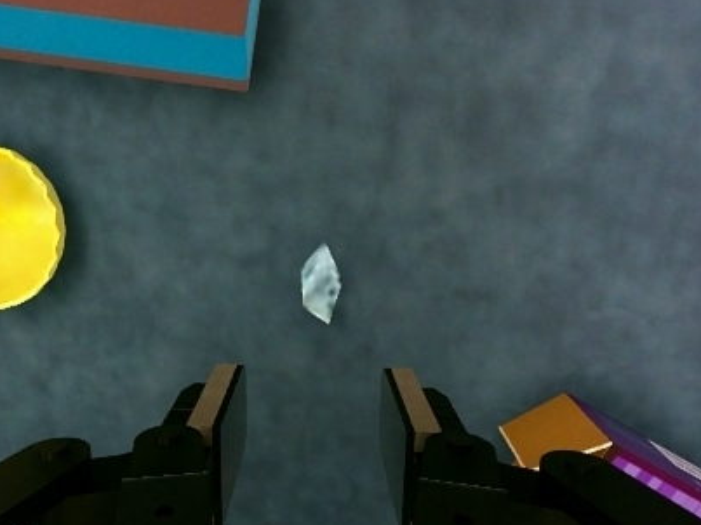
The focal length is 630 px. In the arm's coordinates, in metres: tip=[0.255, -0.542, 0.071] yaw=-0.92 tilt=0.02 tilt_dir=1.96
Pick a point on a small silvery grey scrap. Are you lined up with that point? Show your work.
Small silvery grey scrap: at (324, 285)
Going straight down, the gripper lands at: (318, 328)
Error right in the picture ~ 0.002 m
Error up in the picture ~ 0.016 m
Picture right, in the arm's axes = (cos(yaw), sin(yaw)) = (cos(-0.92), sin(-0.92)) = (0.606, -0.796)
Picture up, in the arm's axes = (-sin(yaw), cos(yaw)) = (0.796, 0.606)
Move = error right * picture right + error up * picture up = 0.002 * (0.606, -0.796) + 0.016 * (0.796, 0.606) = (0.014, 0.008) m
Goal = tip + move = (0.255, -0.542) + (0.014, 0.008) = (0.269, -0.534) m
Distance to move = sqrt(0.014**2 + 0.008**2) = 0.016 m
Lined up (within 0.02 m)? 0.016 < 0.02, so yes
